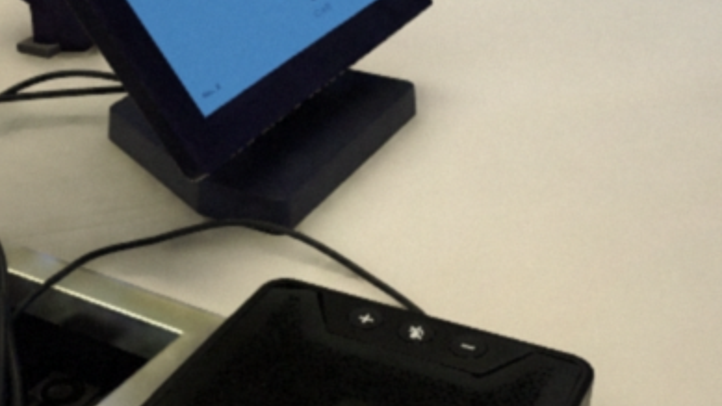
### Which sits further from the lens, the black cable near <179, 232> or the spot at <90, 143>? Answer in JSON.
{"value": "spot at <90, 143>"}

### How much distance lies between the black cable near <179, 232> and the spot at <602, 184>, point to point, in centimetres? Answer in JSON.
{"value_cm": 22.7}

### How far from the camera would you say the spot at <624, 99> is, in centimetres? Answer in JSON.
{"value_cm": 74.4}

### what is distance of the spot at <578, 76> to the camera
(in centimetres) Answer in JSON.
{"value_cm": 77.3}

